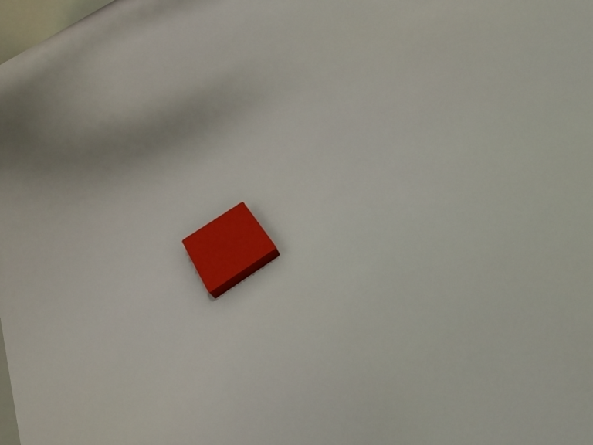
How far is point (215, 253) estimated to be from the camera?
14.0 cm

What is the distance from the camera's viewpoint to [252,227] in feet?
0.466

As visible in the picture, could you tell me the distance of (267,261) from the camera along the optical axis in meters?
0.137

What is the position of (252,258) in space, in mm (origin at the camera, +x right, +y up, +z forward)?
(-14, -12, 134)

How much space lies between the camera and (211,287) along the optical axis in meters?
0.132

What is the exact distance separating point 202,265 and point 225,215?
0.069 ft

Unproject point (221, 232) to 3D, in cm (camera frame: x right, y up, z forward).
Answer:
(-2.7, -0.3, 14.5)

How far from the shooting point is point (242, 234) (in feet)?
0.464

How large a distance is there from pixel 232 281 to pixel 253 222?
0.023m

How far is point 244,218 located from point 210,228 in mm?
13

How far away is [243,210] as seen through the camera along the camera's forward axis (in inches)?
5.82

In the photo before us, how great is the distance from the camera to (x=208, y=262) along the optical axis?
0.454 ft

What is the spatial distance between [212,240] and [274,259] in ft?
0.077

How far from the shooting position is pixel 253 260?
0.134m

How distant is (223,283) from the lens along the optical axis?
0.132m

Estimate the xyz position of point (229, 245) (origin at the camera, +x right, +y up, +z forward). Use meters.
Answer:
(-0.023, -0.008, 0.140)
